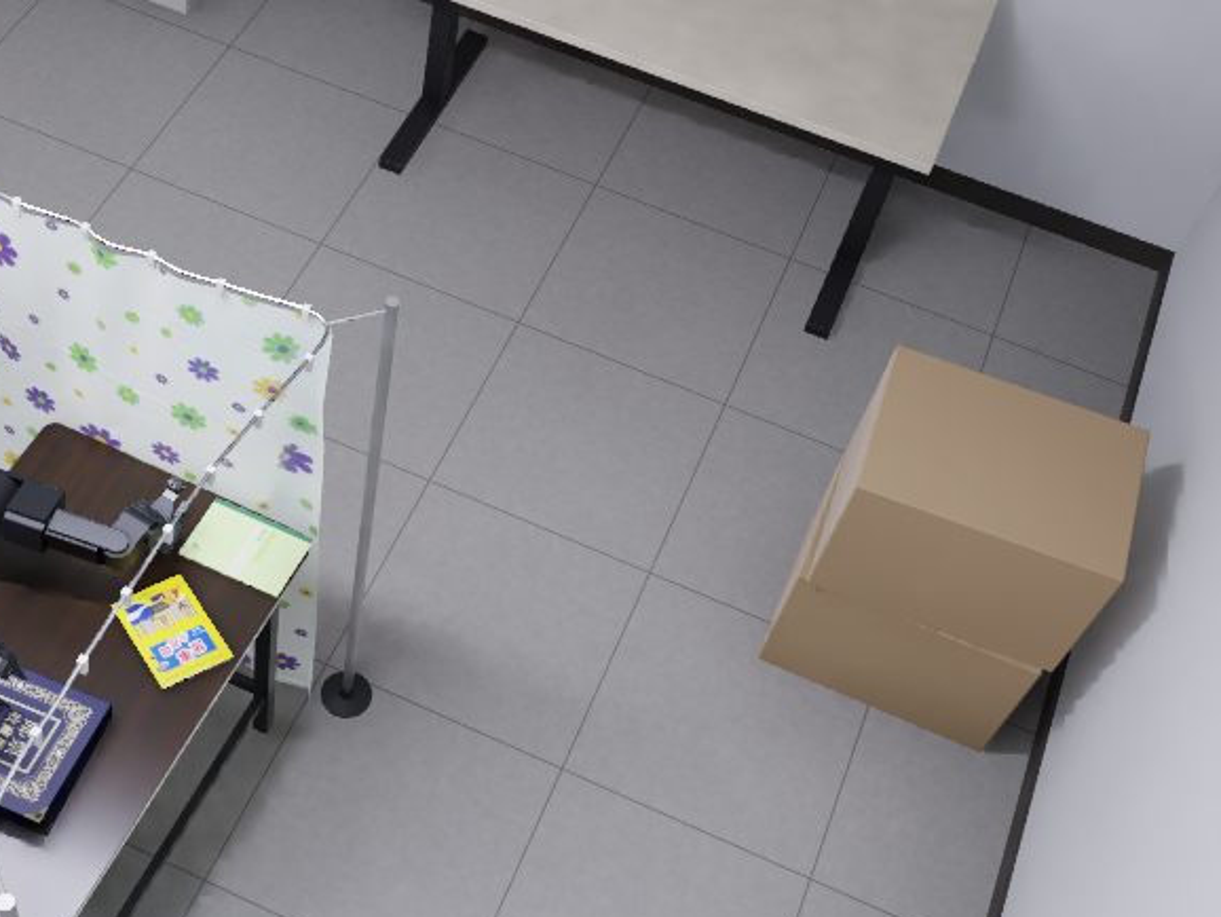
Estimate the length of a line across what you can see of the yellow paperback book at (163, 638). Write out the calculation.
Physical span: about 14.1 cm
Edges: (141, 652), (204, 613)
Span in pixels = sqrt((204 - 141)^2 + (652 - 613)^2) = 74 px
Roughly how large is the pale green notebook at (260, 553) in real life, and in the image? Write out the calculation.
Physical span: about 21.0 cm
Edges: (198, 526), (295, 568)
Span in pixels = sqrt((295 - 198)^2 + (568 - 526)^2) = 106 px
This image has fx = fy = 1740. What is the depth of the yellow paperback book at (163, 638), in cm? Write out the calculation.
Distance = focal length * physical span / span in pixels = 1740 * 14.1 / 74 = 331.5 cm
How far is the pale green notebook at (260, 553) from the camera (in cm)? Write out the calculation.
Distance = focal length * physical span / span in pixels = 1740 * 21.0 / 106 = 344.7 cm
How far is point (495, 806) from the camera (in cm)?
391.6
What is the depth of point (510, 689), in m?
4.090
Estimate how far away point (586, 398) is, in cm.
461.6
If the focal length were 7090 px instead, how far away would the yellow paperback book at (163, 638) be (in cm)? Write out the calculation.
Distance = focal length * physical span / span in pixels = 7090 * 14.1 / 74 = 1350.9 cm
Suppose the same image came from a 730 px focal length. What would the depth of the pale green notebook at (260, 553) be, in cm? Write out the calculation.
Distance = focal length * physical span / span in pixels = 730 * 21.0 / 106 = 144.6 cm
